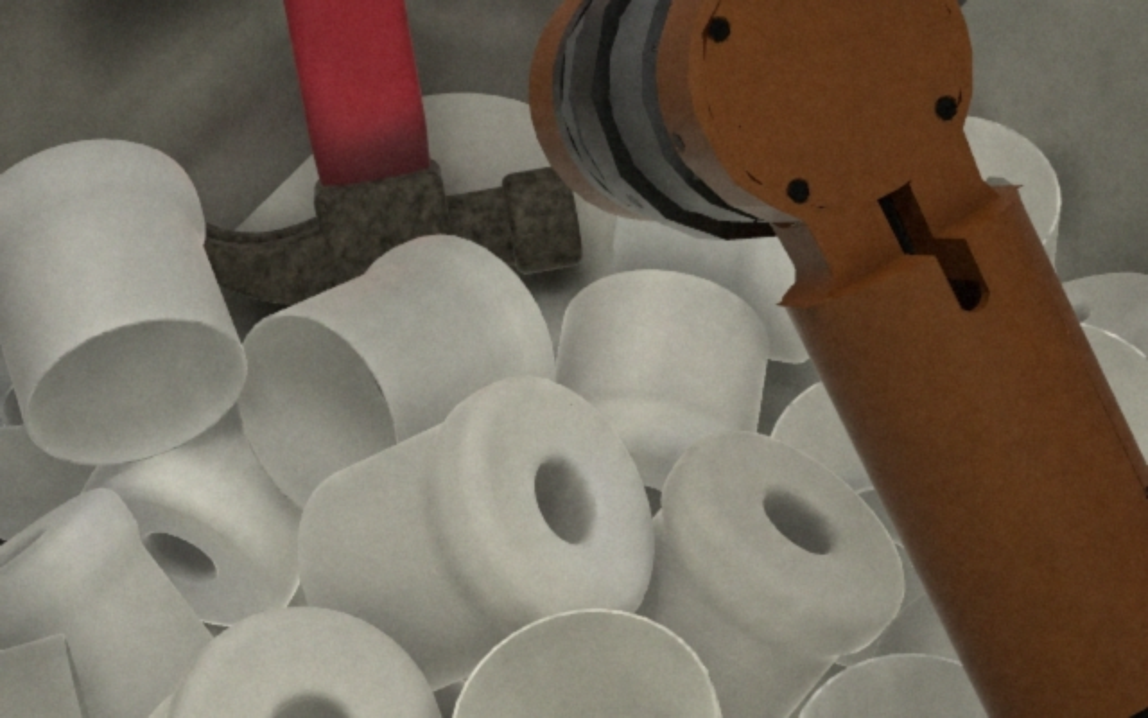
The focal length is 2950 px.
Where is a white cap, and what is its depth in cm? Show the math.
Pixel: (140, 302)
Edge pixels: (62, 145), (154, 455)
Apparent size = sqrt((154 - 62)^2 + (455 - 145)^2) = 323 px
Actual size: about 7.7 cm
Depth = focal length * actual size / apparent size = 2950 * 7.7 / 323 = 70.3 cm
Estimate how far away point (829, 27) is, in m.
0.443
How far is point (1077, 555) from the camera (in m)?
0.446
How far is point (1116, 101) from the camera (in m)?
0.713
